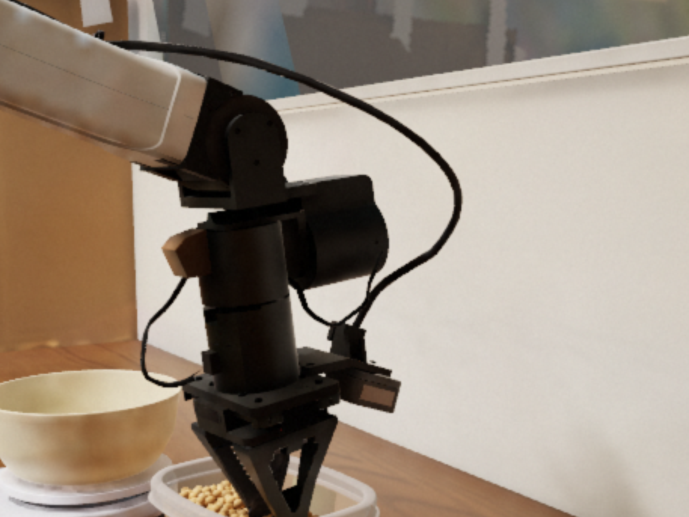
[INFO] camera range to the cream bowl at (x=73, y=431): 73.4 centimeters
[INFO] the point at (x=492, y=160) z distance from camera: 87.5 centimeters
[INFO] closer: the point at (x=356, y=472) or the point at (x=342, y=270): The point at (x=342, y=270)
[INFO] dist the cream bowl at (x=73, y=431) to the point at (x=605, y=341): 42.6 centimeters
